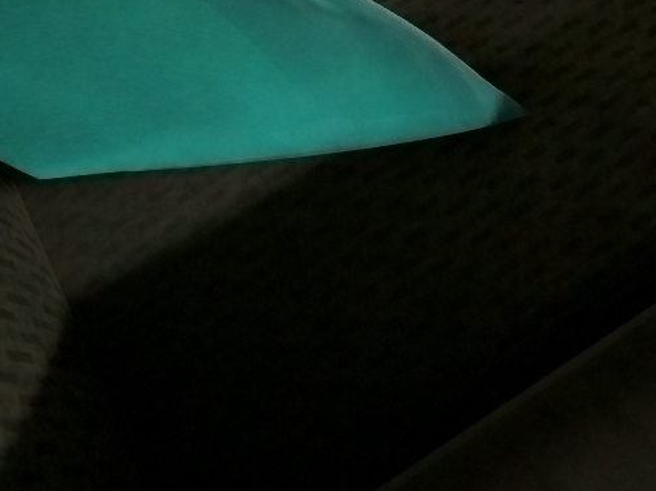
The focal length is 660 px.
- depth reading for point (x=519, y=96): 33.1 centimetres
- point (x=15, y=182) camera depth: 34.1 centimetres
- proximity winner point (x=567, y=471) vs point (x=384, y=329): Point (x=567, y=471)
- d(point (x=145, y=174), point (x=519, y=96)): 19.3 centimetres
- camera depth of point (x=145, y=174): 33.1 centimetres
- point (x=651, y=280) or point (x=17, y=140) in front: Point (x=17, y=140)
